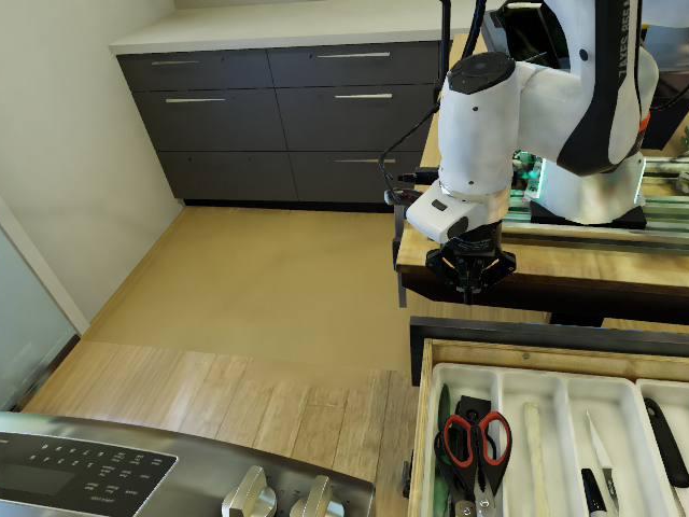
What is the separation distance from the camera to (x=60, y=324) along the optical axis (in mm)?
1896

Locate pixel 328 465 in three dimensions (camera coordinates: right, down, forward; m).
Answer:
(-0.047, 0.639, 1.439)

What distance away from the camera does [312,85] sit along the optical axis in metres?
2.015

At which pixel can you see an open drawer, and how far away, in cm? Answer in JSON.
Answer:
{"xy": [644, 359], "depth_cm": 63.2}

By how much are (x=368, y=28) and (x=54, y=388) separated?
6.004 ft

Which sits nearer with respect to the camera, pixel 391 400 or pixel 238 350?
pixel 391 400

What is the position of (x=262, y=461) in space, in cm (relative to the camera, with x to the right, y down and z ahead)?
(-9.2, 22.7, 52.7)

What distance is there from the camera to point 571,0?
0.581m

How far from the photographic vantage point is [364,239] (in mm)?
2296

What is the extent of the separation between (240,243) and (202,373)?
2.563ft

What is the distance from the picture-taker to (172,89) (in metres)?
2.172

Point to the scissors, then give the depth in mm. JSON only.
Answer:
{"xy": [468, 504], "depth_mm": 560}

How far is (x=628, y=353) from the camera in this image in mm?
642

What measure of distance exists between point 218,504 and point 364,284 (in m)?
1.591

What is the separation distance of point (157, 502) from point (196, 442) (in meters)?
0.087

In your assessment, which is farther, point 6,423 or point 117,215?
point 117,215

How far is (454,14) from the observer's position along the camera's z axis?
6.185 feet

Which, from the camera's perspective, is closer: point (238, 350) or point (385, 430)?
point (385, 430)

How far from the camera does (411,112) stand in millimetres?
1996
